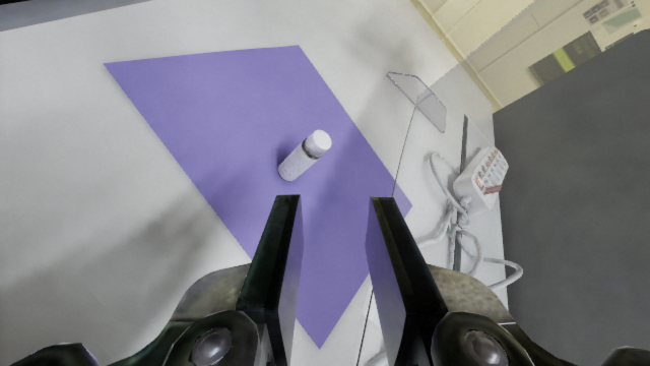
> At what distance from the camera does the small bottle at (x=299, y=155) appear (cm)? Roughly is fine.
23 cm.
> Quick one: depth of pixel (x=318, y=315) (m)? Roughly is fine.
0.23 m from the camera.
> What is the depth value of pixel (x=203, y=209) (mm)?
The camera is 213 mm from pixel (x=203, y=209).
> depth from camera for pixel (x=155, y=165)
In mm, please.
Close to 205 mm.
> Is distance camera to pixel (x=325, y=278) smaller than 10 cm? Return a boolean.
false
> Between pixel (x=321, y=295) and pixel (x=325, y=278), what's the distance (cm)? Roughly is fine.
It's about 2 cm.
